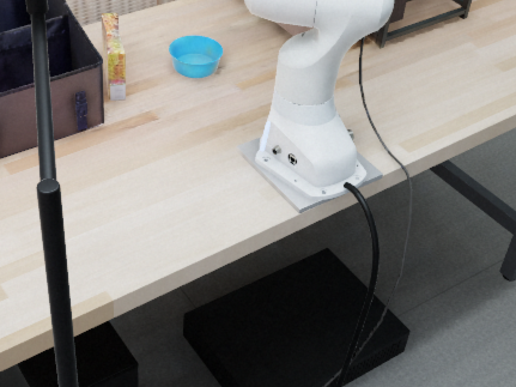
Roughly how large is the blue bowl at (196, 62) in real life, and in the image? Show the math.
Real size ≈ 11.0 cm
Edges: (171, 56), (221, 56)
Size in the image = 221 - 171 = 50 px
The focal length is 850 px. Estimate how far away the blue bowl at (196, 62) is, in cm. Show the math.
Depth = focal length · real size / size in the image = 850 · 11.0 / 50 = 187.0 cm
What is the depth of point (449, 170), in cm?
257.7
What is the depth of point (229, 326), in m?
2.198
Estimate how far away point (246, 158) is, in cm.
163.0
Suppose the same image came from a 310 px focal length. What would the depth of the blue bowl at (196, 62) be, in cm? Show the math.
Depth = focal length · real size / size in the image = 310 · 11.0 / 50 = 68.2 cm
